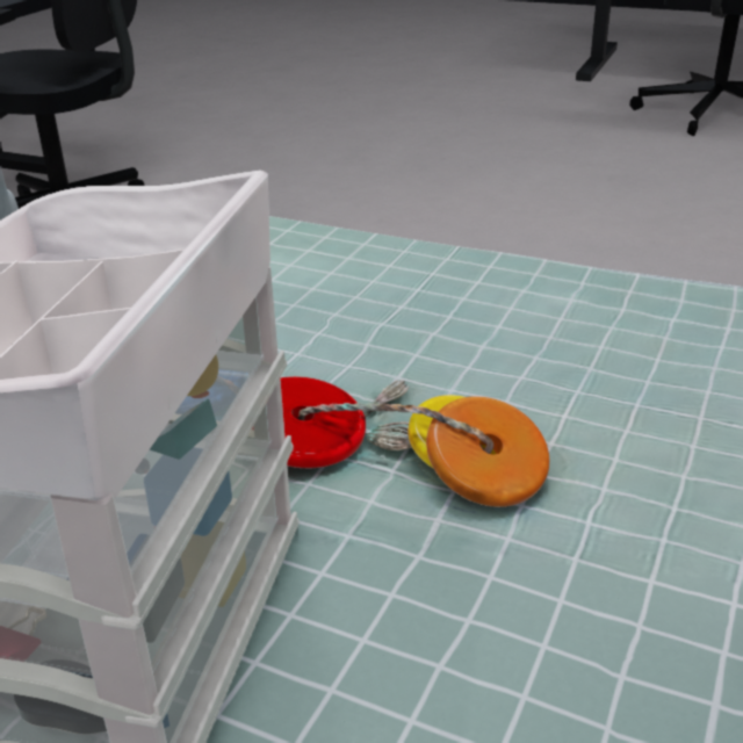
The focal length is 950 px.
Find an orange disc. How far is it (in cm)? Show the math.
Pixel: (519, 466)
Opposite edges: (430, 423), (545, 480)
Size in pixels = √((545 - 430)² + (480 - 423)²) = 128 px
True size ≈ 8.7 cm
Depth = focal length · true size / size in pixels = 950 · 8.7 / 128 = 64.6 cm
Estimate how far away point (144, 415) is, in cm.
38.0
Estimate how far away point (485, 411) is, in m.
0.669
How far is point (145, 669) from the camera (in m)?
0.406
